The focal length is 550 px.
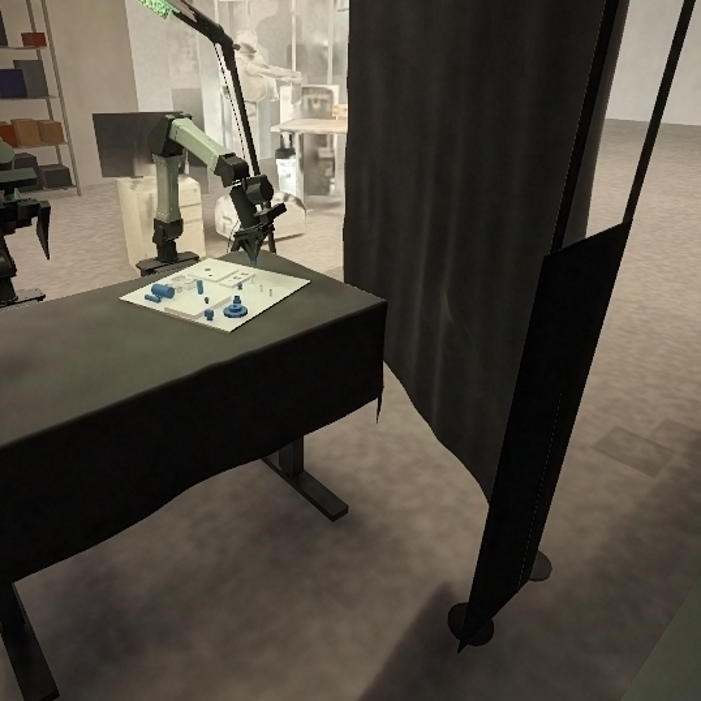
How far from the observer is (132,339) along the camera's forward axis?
126.7cm

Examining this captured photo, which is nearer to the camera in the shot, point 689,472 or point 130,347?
point 130,347

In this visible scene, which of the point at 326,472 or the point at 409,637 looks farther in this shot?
the point at 326,472

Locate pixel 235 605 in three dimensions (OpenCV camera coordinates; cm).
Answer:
(-32.1, 70.3, 150.7)

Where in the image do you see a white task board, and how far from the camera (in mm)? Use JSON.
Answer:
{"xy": [274, 288], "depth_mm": 1553}

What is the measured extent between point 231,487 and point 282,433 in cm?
63.0

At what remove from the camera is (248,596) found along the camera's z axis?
1536mm

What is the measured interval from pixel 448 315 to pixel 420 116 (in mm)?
746

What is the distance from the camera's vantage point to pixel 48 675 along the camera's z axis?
1.265 meters

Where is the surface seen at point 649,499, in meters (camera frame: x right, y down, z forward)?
(0.999, 0.504, 1.993)

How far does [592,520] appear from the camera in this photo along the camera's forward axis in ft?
6.195

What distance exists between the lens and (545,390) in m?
1.171

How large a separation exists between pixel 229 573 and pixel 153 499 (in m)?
0.540

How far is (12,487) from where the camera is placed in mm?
945

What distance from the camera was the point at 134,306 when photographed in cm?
142.7

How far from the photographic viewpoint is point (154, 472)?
115.1cm

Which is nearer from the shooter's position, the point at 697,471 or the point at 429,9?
the point at 429,9

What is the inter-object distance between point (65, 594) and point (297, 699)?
711 millimetres
